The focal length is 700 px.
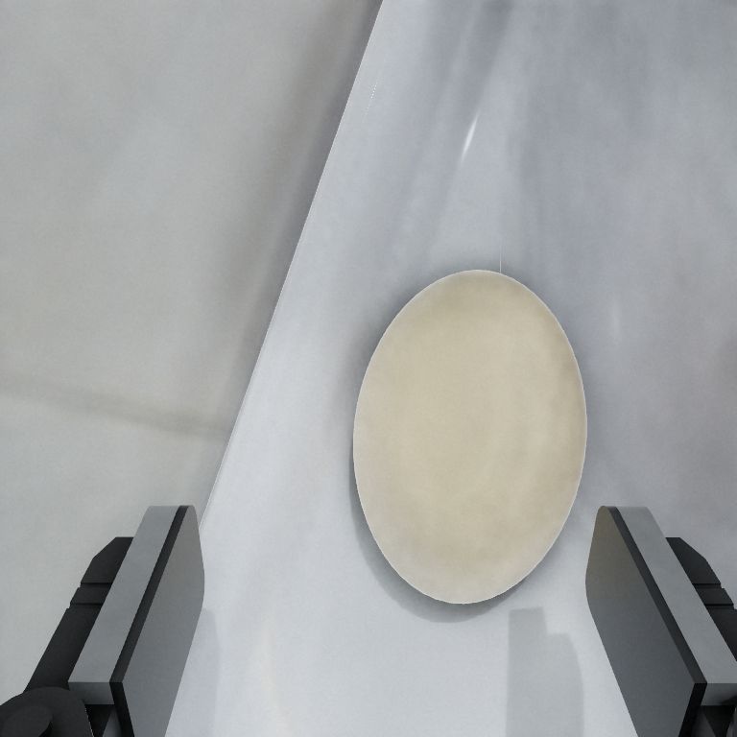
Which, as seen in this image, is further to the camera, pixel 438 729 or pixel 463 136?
pixel 463 136

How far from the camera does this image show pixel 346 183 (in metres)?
0.18

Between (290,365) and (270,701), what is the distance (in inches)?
3.43

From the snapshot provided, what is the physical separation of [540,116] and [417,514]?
118 millimetres

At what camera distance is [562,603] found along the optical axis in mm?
164

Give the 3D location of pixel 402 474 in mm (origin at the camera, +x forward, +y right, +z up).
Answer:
(160, 8, -24)

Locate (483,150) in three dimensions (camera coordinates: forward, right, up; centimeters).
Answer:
(19.6, 3.2, 6.1)

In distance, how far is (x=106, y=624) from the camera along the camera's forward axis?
0.09 m

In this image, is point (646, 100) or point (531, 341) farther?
point (646, 100)

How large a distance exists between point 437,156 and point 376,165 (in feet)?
0.07

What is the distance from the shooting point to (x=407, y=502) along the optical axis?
15.9 cm

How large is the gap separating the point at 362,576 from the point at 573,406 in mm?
71

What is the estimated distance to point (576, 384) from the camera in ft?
0.52

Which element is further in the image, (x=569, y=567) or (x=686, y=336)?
(x=686, y=336)

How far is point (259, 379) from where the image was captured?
174 millimetres

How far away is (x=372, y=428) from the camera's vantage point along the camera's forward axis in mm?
167

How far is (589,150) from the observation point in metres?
0.21
